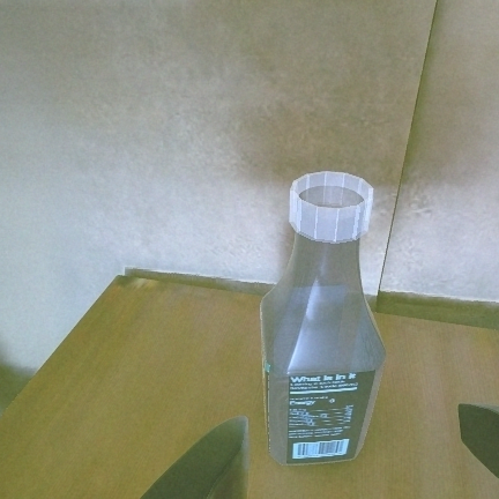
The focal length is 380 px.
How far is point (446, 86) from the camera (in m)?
0.281
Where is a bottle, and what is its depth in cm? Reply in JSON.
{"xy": [315, 311], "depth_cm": 18.2}
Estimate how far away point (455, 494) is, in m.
0.239
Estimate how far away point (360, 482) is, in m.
0.246
